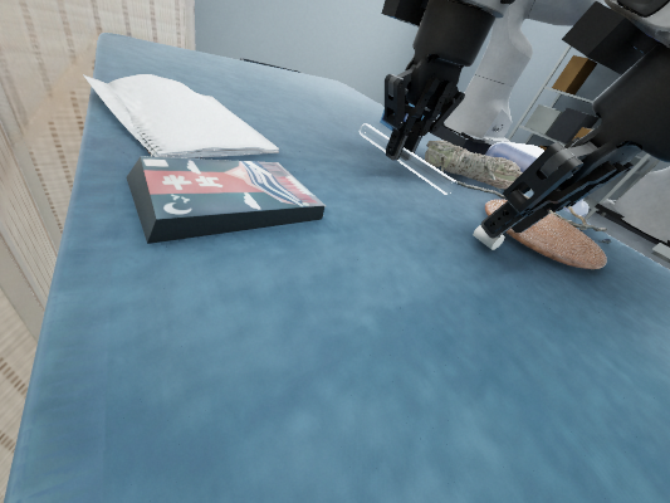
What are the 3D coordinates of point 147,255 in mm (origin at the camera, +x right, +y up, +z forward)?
(-130, -3, 191)

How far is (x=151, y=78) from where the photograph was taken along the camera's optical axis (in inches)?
15.30

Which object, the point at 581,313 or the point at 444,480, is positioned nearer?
the point at 444,480

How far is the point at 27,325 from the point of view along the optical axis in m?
0.450

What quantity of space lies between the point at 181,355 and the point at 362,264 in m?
0.155

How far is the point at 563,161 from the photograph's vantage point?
229 millimetres

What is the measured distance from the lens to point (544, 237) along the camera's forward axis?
0.405 metres

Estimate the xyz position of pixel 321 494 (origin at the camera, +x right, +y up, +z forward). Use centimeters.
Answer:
(-0.7, -10.3, 12.3)

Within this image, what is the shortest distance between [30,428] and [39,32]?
91.6 cm

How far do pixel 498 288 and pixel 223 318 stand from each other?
251 mm

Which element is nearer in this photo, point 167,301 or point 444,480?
point 444,480

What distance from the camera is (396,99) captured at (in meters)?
0.348

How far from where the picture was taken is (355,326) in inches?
7.82

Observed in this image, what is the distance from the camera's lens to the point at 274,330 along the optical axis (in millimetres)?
177

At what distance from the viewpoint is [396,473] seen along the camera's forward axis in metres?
0.138

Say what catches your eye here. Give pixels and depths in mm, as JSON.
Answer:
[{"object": "glass tube", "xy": [415, 165], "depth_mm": 398}]

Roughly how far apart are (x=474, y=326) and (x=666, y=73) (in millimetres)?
207
